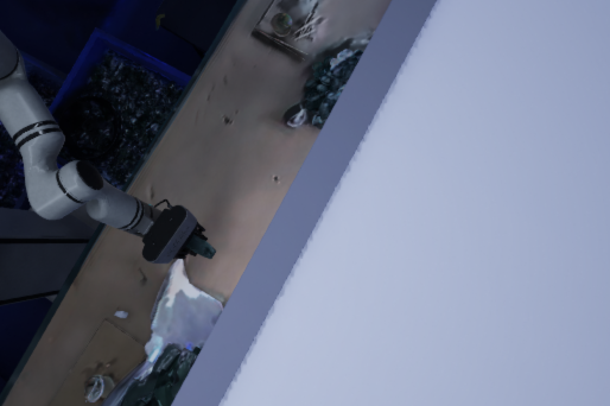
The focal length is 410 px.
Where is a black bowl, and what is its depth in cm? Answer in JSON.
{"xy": [84, 109], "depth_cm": 126.4}
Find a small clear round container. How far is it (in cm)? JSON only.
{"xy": [94, 393], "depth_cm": 87.8}
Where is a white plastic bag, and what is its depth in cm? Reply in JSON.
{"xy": [189, 315], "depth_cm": 90.4}
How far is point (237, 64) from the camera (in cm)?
95.9
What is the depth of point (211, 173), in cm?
93.8
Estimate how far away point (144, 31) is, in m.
1.843
